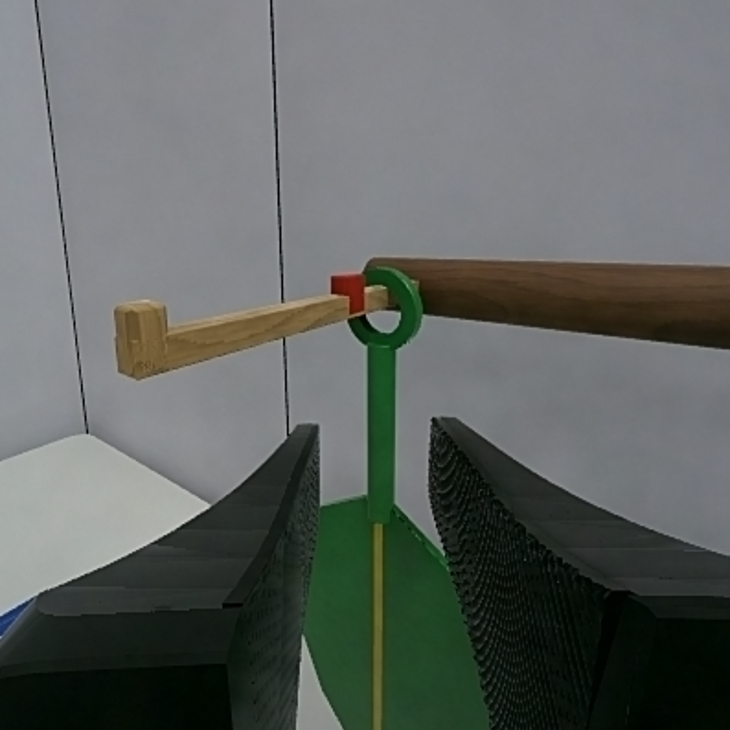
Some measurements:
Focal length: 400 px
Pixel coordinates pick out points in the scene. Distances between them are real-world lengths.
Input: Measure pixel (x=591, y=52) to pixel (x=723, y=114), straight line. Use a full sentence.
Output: Measured in 3D, the distance from pixel (x=591, y=52) to pixel (x=723, y=114) is 6.5 cm.
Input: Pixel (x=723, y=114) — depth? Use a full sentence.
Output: From where the picture was taken, pixel (x=723, y=114) is about 16.5 cm away.
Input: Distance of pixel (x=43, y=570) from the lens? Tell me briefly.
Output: Looking through the camera, pixel (x=43, y=570) is about 37.2 cm away.
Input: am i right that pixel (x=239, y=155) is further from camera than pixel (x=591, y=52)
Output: yep
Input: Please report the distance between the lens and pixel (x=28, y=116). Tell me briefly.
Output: Pixel (x=28, y=116) is at a depth of 44.4 cm.
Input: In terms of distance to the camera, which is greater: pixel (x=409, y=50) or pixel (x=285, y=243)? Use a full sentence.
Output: Comparing pixel (x=285, y=243) and pixel (x=409, y=50), the more distant object is pixel (x=285, y=243).
